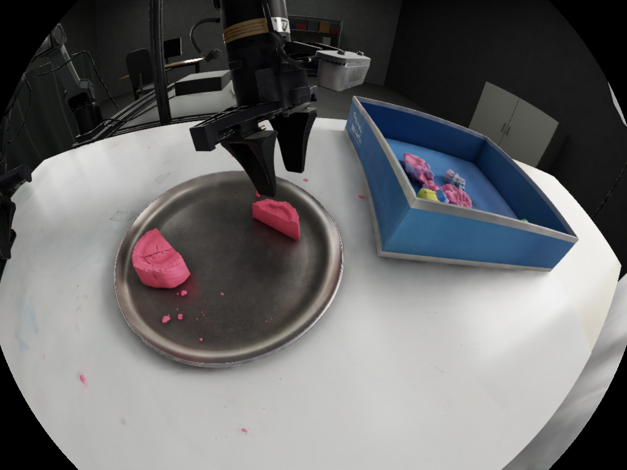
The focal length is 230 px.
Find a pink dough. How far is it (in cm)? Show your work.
Pixel: (270, 215)
Endpoints: (273, 227), (286, 202)
Span in pixels = √((286 − 273)² + (227 − 202)²) = 28 px
Physical span ≈ 3.3 cm
Distance from the camera = focal length × physical span / span in pixels = 230 × 3.3 / 28 = 27.1 cm
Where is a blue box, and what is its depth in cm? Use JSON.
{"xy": [428, 231], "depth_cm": 21.8}
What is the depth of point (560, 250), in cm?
23.1
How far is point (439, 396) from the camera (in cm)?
15.1
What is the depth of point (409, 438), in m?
0.126
